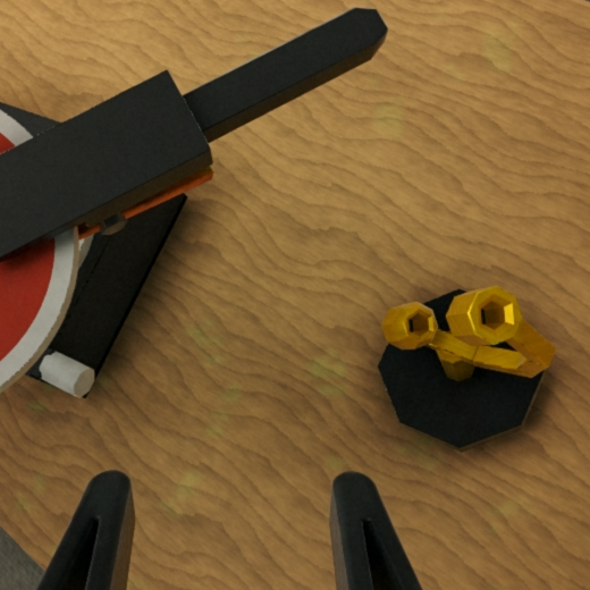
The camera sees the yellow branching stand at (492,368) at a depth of 22.1 centimeters.
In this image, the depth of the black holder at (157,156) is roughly 14.3 centimeters.
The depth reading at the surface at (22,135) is 14.7 centimeters.
